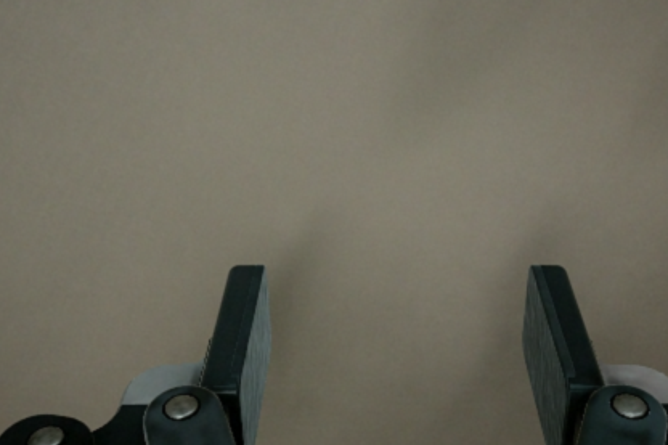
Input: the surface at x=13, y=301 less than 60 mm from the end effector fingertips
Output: No
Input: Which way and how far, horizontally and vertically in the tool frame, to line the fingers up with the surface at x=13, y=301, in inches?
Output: 4.0 to the left, then 1.3 down
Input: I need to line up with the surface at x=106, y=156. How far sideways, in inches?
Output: 2.8 to the left
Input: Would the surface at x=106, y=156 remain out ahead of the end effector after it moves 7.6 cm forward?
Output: No
